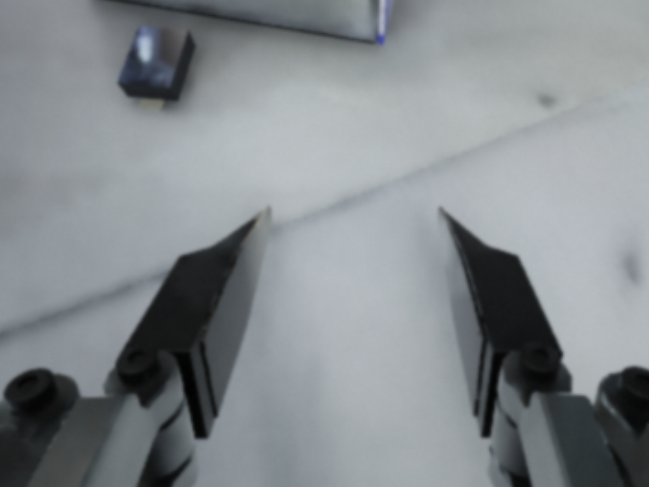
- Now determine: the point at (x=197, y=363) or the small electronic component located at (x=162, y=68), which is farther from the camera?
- The small electronic component located at (x=162, y=68)
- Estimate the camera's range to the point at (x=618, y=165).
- 168 mm
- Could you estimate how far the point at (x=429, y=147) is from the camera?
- 175 mm
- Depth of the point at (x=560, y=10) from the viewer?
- 188 mm
